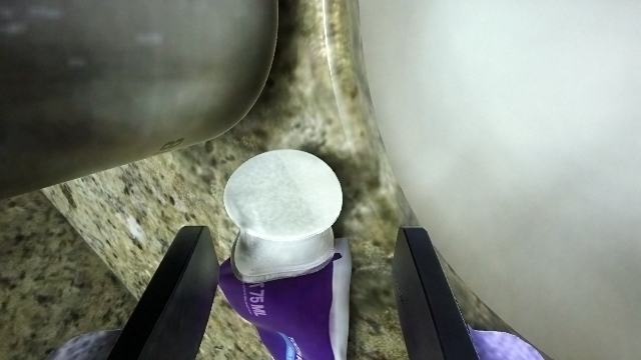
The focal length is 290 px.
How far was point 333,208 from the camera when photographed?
7.6cm

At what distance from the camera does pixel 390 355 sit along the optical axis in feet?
0.414

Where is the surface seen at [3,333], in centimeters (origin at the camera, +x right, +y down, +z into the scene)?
(-20.6, 10.0, 18.8)

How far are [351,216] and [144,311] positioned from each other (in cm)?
7.0

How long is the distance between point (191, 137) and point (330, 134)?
0.141 feet

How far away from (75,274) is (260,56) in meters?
0.255

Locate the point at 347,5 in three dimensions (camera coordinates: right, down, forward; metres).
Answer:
(0.008, -0.052, 0.086)

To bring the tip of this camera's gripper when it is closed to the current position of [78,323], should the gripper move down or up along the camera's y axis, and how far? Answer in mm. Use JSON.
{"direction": "down", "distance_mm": 86}

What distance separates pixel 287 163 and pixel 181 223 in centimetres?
10.8

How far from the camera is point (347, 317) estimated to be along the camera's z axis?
0.391 ft

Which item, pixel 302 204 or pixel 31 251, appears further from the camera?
pixel 31 251

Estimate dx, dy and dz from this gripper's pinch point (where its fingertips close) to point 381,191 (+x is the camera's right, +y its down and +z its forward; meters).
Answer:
(0.025, -0.015, 0.014)

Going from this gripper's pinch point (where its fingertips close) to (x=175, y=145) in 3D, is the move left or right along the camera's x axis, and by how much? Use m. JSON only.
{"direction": "left", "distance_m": 0.036}

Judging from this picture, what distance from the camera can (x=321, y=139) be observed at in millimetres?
101

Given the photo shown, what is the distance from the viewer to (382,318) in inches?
4.72

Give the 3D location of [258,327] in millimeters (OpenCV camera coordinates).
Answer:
(-29, 68, 134)

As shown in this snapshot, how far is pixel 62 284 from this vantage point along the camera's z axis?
21.9cm

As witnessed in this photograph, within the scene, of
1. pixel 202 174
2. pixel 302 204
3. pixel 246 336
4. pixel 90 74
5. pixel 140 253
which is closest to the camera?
pixel 90 74

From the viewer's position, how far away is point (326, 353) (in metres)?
0.125

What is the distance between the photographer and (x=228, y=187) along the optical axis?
7.7cm

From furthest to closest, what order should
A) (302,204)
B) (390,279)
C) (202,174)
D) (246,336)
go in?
(246,336)
(202,174)
(390,279)
(302,204)

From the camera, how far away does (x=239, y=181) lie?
0.079 meters

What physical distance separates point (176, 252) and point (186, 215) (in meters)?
0.098

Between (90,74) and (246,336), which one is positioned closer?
(90,74)

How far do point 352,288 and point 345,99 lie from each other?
0.253ft

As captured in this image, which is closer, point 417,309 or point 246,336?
point 417,309

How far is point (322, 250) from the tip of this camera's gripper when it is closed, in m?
0.010
